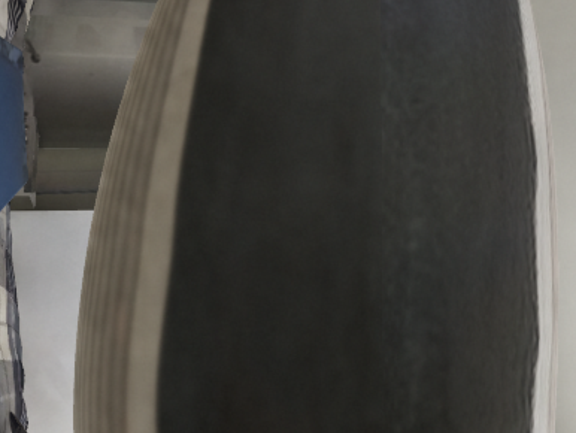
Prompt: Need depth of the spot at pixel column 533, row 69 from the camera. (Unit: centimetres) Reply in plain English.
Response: The spot at pixel column 533, row 69 sits about 11.1cm away.

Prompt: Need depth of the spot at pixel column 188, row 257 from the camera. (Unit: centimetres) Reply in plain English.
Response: The spot at pixel column 188, row 257 sits about 8.7cm away.

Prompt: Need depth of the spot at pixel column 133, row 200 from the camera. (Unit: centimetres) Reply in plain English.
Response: The spot at pixel column 133, row 200 sits about 9.2cm away.

